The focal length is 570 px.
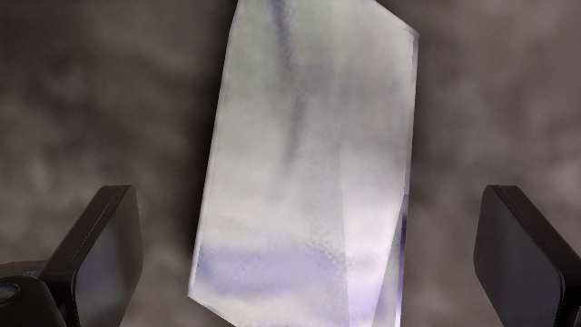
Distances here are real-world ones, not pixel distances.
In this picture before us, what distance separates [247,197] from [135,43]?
0.048m

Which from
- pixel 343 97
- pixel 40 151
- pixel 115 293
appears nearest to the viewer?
pixel 115 293

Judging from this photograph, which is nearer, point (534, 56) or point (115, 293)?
point (115, 293)

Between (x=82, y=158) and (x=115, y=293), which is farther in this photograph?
(x=82, y=158)

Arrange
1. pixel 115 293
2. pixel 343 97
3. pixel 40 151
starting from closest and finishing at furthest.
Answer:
pixel 115 293, pixel 343 97, pixel 40 151

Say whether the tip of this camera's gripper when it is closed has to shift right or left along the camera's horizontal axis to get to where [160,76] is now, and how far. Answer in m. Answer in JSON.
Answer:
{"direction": "left", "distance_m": 0.037}

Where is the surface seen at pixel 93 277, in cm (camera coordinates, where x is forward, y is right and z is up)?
(9.5, -3.3, -1.9)

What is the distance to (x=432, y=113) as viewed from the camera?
0.468ft

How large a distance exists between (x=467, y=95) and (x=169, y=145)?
76 millimetres

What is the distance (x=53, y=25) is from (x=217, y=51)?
0.041m

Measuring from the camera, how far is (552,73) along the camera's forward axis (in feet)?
0.457

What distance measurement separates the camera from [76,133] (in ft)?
0.483

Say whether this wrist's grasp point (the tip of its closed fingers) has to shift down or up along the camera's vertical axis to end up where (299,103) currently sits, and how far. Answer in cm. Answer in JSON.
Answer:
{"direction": "up", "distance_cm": 2.4}

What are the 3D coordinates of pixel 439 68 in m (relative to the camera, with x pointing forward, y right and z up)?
(0.140, 0.037, 0.023)

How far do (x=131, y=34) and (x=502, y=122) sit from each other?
0.095m

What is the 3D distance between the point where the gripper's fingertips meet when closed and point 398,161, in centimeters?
2.4

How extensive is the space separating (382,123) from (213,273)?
0.053 metres

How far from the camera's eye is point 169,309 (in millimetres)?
156

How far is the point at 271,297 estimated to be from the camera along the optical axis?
134mm

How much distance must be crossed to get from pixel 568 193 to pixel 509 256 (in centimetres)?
4.9

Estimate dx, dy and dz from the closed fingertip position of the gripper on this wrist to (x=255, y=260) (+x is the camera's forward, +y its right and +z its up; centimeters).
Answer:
(0.0, -1.2, -1.3)

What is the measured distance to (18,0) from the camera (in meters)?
0.141

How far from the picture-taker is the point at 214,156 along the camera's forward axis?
5.22 inches

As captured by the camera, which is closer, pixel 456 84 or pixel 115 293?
pixel 115 293

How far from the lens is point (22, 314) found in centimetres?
7.5

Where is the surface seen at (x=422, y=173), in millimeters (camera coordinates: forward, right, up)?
(146, 34, -3)

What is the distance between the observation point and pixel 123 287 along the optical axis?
0.369 ft
